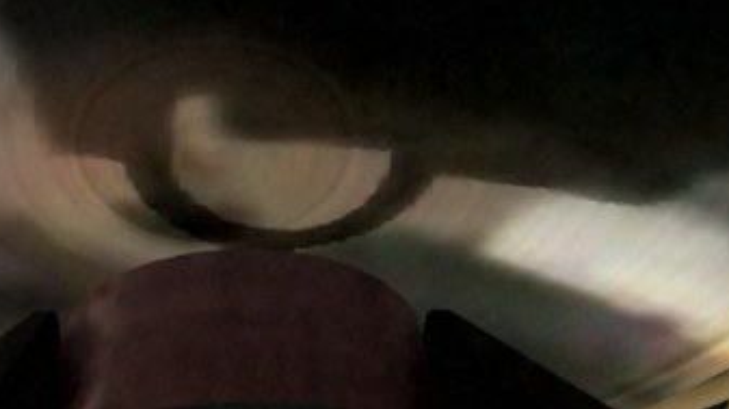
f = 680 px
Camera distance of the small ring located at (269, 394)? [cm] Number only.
6.8
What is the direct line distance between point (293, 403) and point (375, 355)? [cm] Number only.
1.3
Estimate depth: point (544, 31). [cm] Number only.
10.3
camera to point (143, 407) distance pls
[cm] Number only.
6.6
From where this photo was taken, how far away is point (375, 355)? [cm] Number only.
7.8
